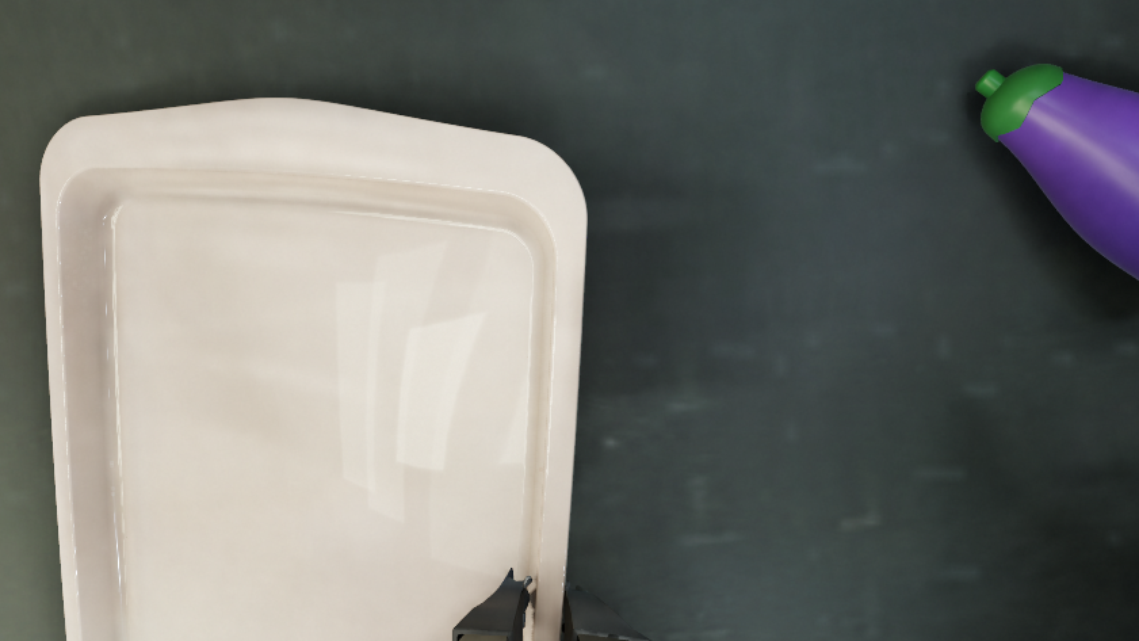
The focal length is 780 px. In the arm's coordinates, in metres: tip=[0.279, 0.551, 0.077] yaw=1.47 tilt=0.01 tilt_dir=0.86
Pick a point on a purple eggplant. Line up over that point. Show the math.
Purple eggplant: at (1138, 202)
Spot straight below the gripper: (546, 541)
Error right in the picture ~ 0.140 m
Error up in the picture ~ 0.099 m
Picture right, in the arm's axes = (cos(yaw), sin(yaw)) = (cos(1.47), sin(1.47)) = (0.101, 0.995)
Picture up, in the arm's axes = (-sin(yaw), cos(yaw)) = (-0.995, 0.101)
Move = error right * picture right + error up * picture up = 0.140 * (0.101, 0.995) + 0.099 * (-0.995, 0.101) = (-0.084, 0.149) m
New position = tip + move = (0.279, 0.551) + (-0.084, 0.149) = (0.195, 0.700) m
Length of the move = sqrt((-0.084)**2 + 0.149**2) = 0.171 m
Lined up before the move (within 0.02 m)? 0.171 >= 0.02, so no
